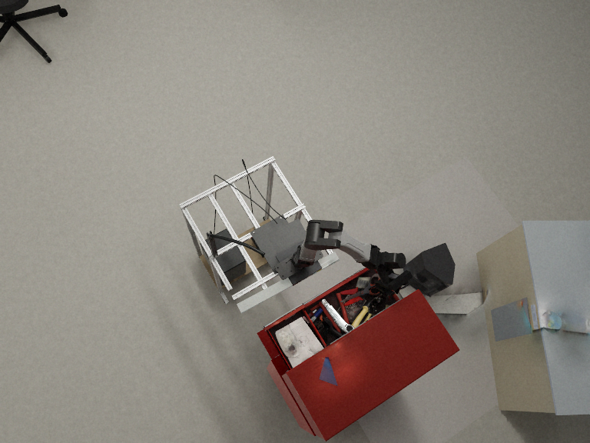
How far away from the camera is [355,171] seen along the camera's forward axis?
327.1 centimetres

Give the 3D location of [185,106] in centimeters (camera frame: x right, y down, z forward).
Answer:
(-70.2, -73.6, 331.9)

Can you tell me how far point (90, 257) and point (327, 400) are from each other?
5.823 feet

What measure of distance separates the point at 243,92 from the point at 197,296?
1.359 m

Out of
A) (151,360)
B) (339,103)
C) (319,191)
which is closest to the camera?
(151,360)

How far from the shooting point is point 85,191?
3083 mm

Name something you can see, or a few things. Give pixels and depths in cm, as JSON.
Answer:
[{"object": "clear plastic bag", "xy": [293, 348], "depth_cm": 195.5}, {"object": "small open red drawer", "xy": [280, 321], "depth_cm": 196.2}]

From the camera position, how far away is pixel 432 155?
335.1 centimetres

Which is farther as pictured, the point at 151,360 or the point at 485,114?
the point at 485,114

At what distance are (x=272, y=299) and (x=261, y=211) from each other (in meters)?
0.541

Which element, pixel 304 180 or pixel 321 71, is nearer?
pixel 304 180

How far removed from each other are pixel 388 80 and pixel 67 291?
2.410 meters

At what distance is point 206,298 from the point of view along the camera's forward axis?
2941 millimetres

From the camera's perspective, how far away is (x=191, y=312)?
9.543 feet

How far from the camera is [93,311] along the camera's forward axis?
9.404 feet

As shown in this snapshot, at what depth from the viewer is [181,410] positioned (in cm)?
274.2

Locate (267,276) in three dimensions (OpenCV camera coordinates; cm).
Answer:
(-11.1, 22.4, 211.4)

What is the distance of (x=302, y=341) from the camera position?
1974 millimetres
